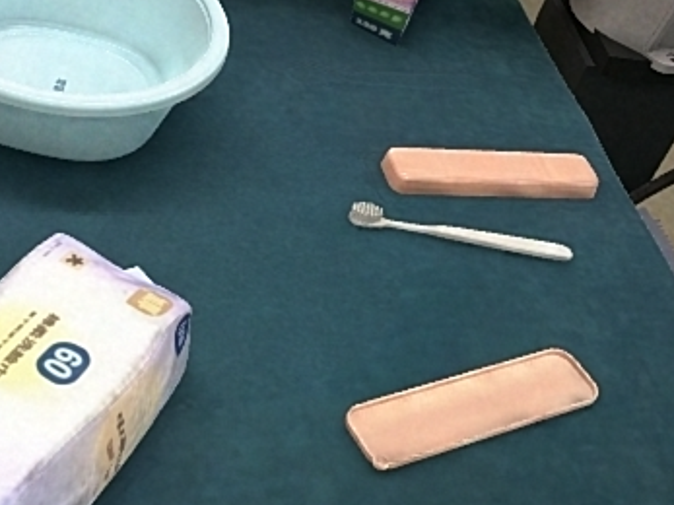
**Question:** How much distance lies between the light blue basin at <68, 80> and the light purple tissue pack at <90, 393>, point to point?
[a] 40.4 cm
[b] 61.6 cm
**Answer:** a

**Question:** The light blue basin at <68, 80> — depth?
[a] 175.4 cm
[b] 95.6 cm
**Answer:** b

**Question:** Determine the distance from the pink toothbrush case at <410, 177> to the white toothbrush at <539, 249>.
[a] 7.1 cm
[b] 4.2 cm
[c] 11.8 cm
**Answer:** c

**Question:** How far does the camera sit from the white toothbrush at <539, 249>?
[a] 95.2 cm
[b] 177.6 cm
[c] 51.1 cm
[d] 331.2 cm
**Answer:** a

**Question:** From this vantage point, how far off is the pink toothbrush case at <410, 177>?
[a] 96.5 cm
[b] 193.6 cm
**Answer:** a

**Question:** Given the surface at <389, 317> and the light purple tissue pack at <90, 393>, return the one farther from the camera.
[a] the light purple tissue pack at <90, 393>
[b] the surface at <389, 317>
**Answer:** b

